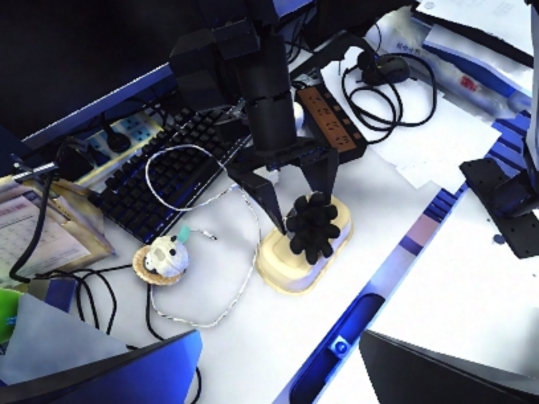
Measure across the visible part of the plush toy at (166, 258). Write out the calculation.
Real size ≈ 7.2 cm
Endpoints: (157, 238), (177, 281)
Size in pixels = sqrt((177 - 157)^2 + (281 - 238)^2) = 47 px
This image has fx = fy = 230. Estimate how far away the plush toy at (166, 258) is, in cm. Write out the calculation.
Distance from the camera = focal length * real size / size in pixels = 230 * 7.2 / 47 = 35.2 cm
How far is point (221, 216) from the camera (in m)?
0.416
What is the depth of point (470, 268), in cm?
37.6
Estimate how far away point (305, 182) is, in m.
0.444
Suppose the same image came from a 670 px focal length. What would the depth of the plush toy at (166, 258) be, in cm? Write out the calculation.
Distance from the camera = focal length * real size / size in pixels = 670 * 7.2 / 47 = 102.6 cm
